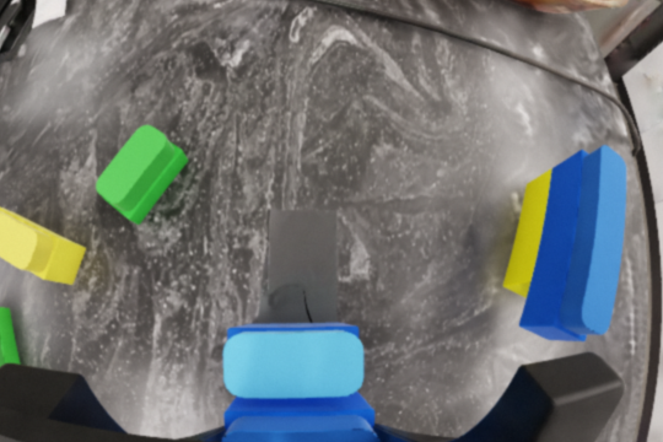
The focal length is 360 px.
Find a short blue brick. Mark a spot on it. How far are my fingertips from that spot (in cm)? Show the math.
Where the fingertips would meet: at (297, 434), depth ≈ 14.6 cm
Short blue brick: at (333, 351), depth ≈ 14.8 cm
Ahead = object depth - fingertip depth = 14.8 - 14.6 = 0.2 cm
Right of the fingertips ≈ 1.5 cm
Down from the fingertips ≈ -3.9 cm
Straight-line distance = sqrt(ahead^2 + right^2 + down^2) = sqrt(0.2^2 + 1.5^2 + (-3.9)^2) = 4.2 cm
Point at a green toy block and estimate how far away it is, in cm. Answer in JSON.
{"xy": [130, 182], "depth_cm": 22.2}
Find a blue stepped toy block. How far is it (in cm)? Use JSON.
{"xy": [575, 312], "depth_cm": 15.5}
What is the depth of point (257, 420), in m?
0.132
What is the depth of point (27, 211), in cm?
25.9
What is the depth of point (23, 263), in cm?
19.3
